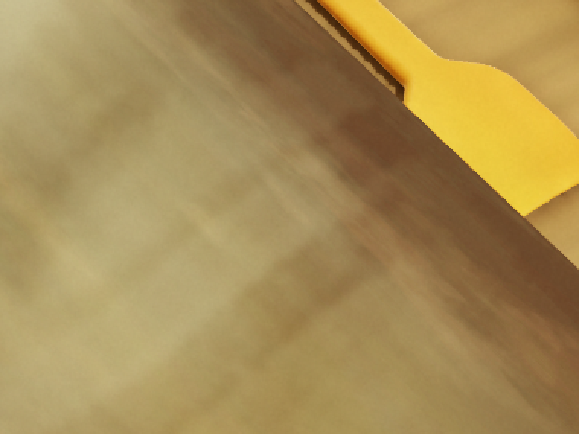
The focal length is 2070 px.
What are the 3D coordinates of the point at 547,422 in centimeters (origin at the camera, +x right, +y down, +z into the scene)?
(5.9, 4.7, 46.9)

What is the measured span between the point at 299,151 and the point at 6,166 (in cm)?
15.0

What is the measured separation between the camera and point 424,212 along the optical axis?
22.22 inches

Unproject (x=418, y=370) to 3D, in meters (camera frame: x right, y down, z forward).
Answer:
(0.028, 0.033, 0.446)

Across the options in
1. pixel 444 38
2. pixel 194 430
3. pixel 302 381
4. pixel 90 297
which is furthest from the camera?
pixel 444 38

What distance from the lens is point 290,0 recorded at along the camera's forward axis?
69.9 centimetres

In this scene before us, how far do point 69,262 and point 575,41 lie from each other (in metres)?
0.524

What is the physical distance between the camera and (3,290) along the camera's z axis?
0.351 meters

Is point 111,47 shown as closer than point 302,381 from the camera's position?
No

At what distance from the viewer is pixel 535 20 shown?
88.1 centimetres

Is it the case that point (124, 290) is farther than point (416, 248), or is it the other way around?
point (416, 248)

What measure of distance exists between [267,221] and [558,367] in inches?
3.54

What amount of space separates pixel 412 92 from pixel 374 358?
0.415 m

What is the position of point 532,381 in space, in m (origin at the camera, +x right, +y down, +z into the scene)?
(0.058, 0.039, 0.490)

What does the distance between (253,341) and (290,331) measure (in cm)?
1.9

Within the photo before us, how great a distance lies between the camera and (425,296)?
497 mm

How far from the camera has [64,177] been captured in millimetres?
417

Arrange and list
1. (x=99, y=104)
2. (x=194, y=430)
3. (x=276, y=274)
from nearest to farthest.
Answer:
(x=194, y=430) < (x=276, y=274) < (x=99, y=104)

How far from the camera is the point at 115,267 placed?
391 millimetres

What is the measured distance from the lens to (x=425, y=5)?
0.891 meters

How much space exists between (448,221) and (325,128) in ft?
0.142

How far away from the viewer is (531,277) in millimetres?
573

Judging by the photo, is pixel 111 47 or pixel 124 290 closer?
pixel 124 290
